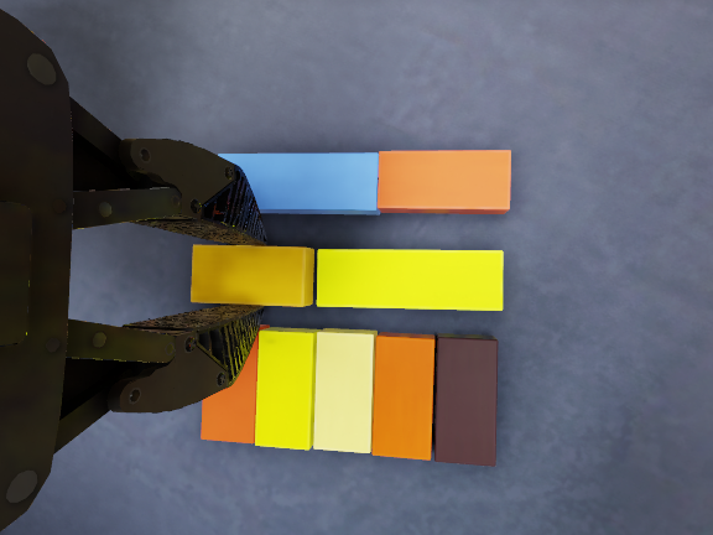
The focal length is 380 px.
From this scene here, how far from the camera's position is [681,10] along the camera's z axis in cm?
17.2

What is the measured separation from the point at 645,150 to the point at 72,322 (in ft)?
0.76

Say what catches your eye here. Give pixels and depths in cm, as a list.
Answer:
- dark brown block (457,393): 17.6 cm
- red-orange block (479,172): 17.7 cm
- golden yellow block (246,285): 19.0 cm
- orange block (407,354): 18.2 cm
- pale yellow block (337,400): 18.8 cm
- long yellow block (359,278): 18.8 cm

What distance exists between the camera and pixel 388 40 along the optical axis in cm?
20.2

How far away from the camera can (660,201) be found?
0.563 ft

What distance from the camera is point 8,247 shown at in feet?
0.20

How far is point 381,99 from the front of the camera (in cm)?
20.2

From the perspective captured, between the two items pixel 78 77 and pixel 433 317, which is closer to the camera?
pixel 433 317

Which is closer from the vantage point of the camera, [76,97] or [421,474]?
[421,474]

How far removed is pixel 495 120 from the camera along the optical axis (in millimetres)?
189

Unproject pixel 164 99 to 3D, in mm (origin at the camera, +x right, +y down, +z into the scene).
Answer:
(-107, -95, 229)

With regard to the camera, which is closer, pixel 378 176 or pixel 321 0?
pixel 378 176

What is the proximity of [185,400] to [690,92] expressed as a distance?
254mm

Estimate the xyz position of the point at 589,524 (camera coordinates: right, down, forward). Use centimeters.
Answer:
(11.4, 12.4, 17.5)

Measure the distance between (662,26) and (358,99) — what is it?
0.15 m

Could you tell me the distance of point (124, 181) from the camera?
0.388 feet

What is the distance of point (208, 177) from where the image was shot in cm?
13.7

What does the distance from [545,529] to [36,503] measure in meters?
0.28
